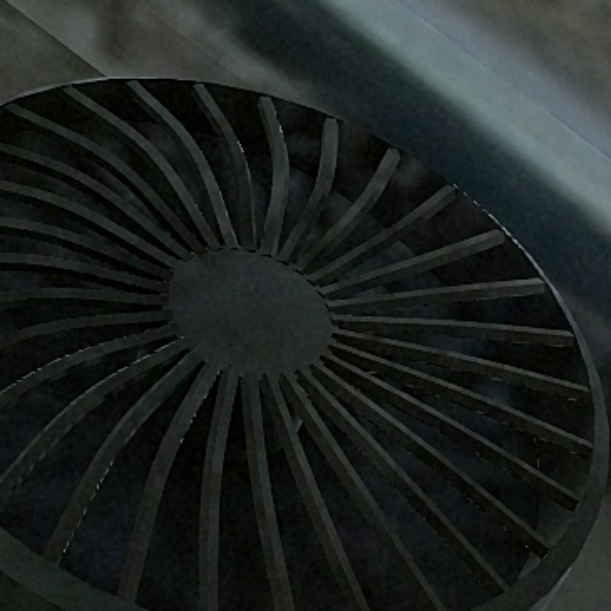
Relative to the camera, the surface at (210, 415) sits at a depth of 43.1 centimetres.
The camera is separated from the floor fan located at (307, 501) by 40.6 centimetres.
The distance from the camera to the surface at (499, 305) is 48.8 centimetres.
